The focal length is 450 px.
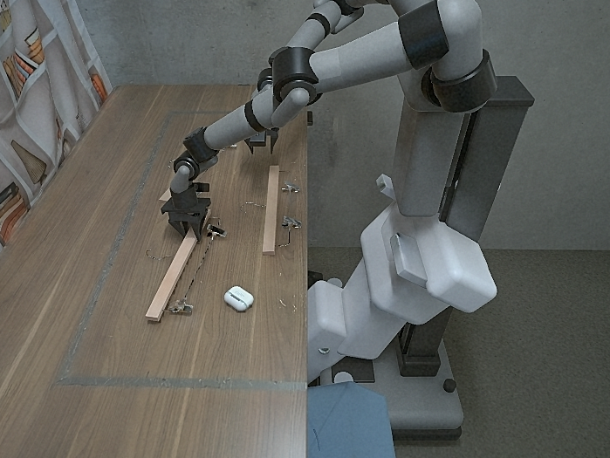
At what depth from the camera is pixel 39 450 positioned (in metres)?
0.739

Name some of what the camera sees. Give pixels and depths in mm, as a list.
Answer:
- white case (234, 298): 951 mm
- wooden hanger (270, 222): 1140 mm

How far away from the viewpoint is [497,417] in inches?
65.79

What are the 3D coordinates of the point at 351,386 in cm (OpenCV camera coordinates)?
(13.2, 45.2, 129.0)

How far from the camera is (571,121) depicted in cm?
185.2

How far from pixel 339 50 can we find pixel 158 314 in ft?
2.008

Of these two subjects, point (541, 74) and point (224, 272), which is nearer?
point (224, 272)

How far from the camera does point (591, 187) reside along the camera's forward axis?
206.4 cm

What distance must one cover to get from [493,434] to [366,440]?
709 mm

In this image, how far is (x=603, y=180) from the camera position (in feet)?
6.687

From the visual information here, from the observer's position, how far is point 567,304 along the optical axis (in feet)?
6.779

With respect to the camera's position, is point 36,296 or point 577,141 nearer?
point 36,296

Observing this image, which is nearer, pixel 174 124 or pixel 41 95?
pixel 41 95

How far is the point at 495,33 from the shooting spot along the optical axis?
1.629 meters

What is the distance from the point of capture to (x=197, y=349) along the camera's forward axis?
2.900ft

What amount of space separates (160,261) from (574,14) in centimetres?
160.2

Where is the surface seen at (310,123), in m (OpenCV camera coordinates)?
(0.018, -0.373, 1.604)

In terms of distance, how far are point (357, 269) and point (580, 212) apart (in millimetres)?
1350
